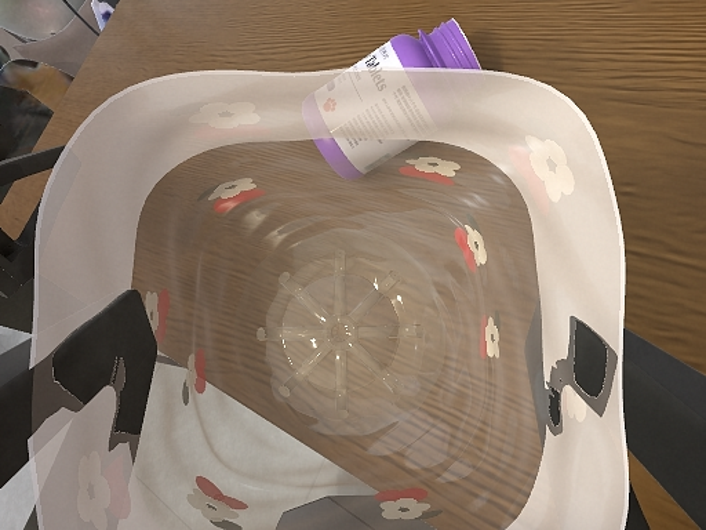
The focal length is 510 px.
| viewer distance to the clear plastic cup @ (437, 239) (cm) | 12.3 |
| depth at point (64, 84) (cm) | 155.4 |
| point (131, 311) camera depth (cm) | 7.7 |
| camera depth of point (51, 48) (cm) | 160.8 |
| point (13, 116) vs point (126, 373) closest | point (126, 373) |
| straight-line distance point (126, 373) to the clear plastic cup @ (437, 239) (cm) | 7.6 |
